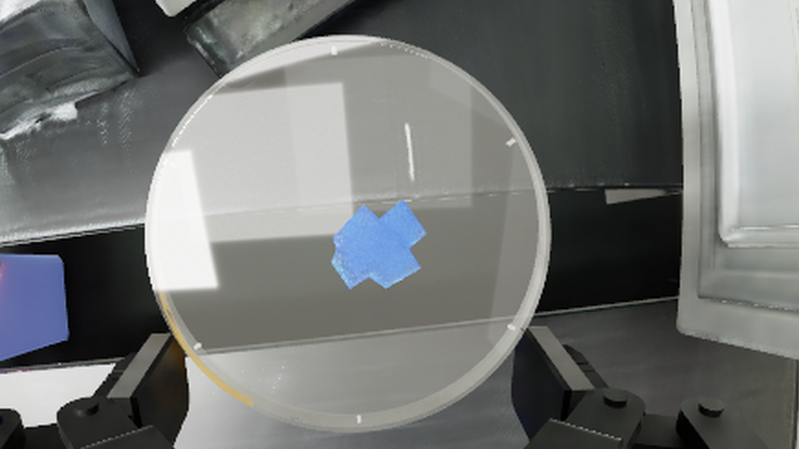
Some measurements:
Question: Straight-line distance, gripper fingertips to the white capped bottle located at <13, 310>? Tell me briefly.
Answer: approx 28.8cm

